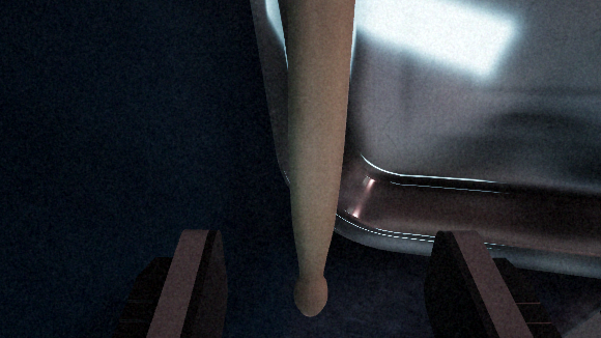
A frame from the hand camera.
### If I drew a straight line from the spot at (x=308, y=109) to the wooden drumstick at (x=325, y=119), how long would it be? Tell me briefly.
Between the spot at (x=308, y=109) and the wooden drumstick at (x=325, y=119), the distance is 0.006 m.

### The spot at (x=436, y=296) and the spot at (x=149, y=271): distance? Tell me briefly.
Taking depth into account, the spot at (x=436, y=296) and the spot at (x=149, y=271) are 0.056 m apart.

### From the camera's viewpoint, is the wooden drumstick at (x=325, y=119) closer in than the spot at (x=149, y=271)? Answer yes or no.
No

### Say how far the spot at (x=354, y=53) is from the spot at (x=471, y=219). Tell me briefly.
The Euclidean distance from the spot at (x=354, y=53) to the spot at (x=471, y=219) measures 0.067 m.

